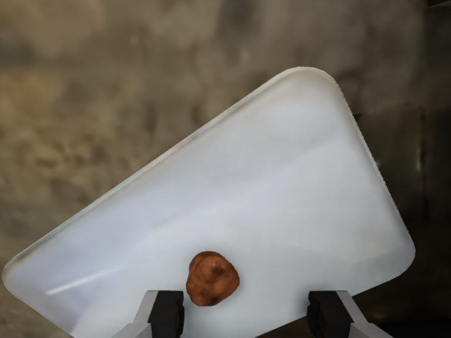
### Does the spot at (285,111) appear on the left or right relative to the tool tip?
Right

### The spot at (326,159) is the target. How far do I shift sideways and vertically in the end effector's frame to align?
Right: 34 millimeters and up: 59 millimeters

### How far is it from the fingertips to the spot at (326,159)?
About 70 millimeters

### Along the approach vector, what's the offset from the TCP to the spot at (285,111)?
About 12 millimeters

